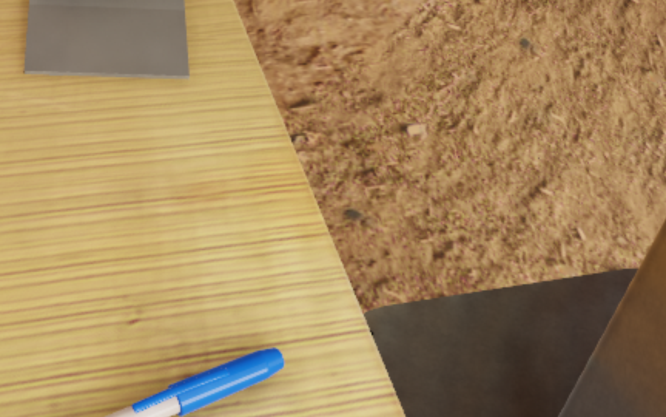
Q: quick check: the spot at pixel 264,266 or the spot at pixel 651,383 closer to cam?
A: spot at pixel 264,266
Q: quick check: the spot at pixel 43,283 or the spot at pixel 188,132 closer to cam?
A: spot at pixel 43,283
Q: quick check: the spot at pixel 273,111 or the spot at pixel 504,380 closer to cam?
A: spot at pixel 273,111
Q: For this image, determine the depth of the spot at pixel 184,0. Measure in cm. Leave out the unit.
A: 48.5
